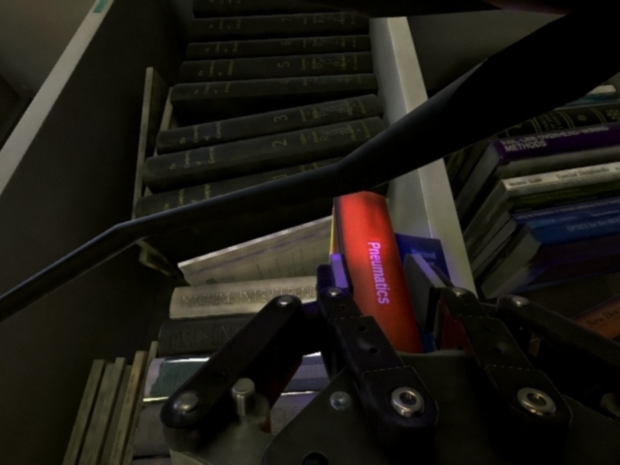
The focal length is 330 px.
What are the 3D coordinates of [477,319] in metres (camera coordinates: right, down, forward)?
(0.049, 0.026, 0.097)

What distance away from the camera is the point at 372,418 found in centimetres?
6.7

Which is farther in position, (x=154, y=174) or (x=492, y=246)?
(x=492, y=246)

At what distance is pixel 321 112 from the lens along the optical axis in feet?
1.33

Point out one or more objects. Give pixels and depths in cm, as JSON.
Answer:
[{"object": "pale journal", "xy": [239, 250], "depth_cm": 35.1}, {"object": "large dark volume", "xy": [321, 116], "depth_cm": 40.4}]

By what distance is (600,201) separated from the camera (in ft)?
1.36

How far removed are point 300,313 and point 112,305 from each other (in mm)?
408

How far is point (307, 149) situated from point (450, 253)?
7.96 inches

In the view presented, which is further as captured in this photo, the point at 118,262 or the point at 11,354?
the point at 118,262

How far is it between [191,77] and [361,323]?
1.630 ft

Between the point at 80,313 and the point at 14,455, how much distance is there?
13.4 cm

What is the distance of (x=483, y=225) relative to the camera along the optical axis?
483 mm

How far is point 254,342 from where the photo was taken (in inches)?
3.70

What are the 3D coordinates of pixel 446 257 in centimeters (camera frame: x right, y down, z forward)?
(9.9, 1.8, 23.9)

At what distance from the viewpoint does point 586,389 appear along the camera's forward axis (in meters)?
0.10

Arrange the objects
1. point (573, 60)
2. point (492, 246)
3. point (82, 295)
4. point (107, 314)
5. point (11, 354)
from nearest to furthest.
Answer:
point (573, 60) → point (11, 354) → point (82, 295) → point (107, 314) → point (492, 246)

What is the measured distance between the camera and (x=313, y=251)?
409mm

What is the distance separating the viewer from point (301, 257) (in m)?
0.41
